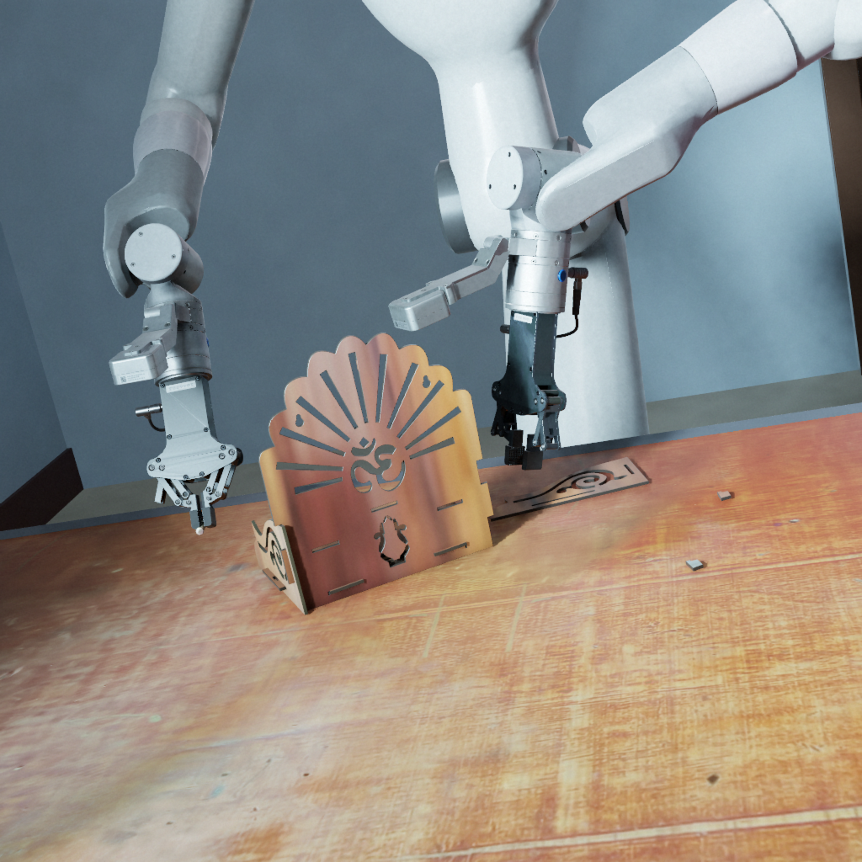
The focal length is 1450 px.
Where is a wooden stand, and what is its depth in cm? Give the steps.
Position in the image: (309, 560)
Edge pixels: (266, 497), (475, 420)
Size in the image = √((475 − 266)² + (497 − 420)²) = 223 px
Physical size ≈ 19.8 cm
Distance = focal length × physical size ÷ size in the image = 1450 × 19.8 ÷ 223 = 128.7 cm
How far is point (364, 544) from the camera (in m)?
1.272
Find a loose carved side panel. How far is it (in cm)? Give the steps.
Position in the image: (598, 489)
Edge pixels: (504, 503), (638, 470)
Size in the image = √((638 − 504)² + (503 − 470)²) = 138 px
Physical size ≈ 13.7 cm
Distance = focal length × physical size ÷ size in the image = 1450 × 13.7 ÷ 138 = 143.9 cm
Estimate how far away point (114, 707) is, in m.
1.159
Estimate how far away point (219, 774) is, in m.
1.015
